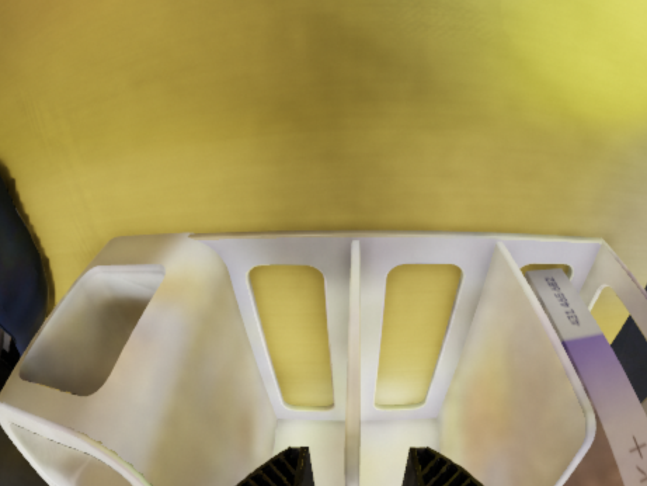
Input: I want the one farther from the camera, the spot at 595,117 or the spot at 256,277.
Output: It's the spot at 256,277.
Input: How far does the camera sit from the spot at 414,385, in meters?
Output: The spot at 414,385 sits about 0.274 meters away.
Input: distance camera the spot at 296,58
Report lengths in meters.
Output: It's roughly 0.141 meters from the lens.
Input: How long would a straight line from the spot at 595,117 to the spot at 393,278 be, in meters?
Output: Just about 0.159 meters.
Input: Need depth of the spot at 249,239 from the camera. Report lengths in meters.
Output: 0.191 meters from the camera.
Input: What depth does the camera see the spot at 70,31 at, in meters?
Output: Approximately 0.128 meters.
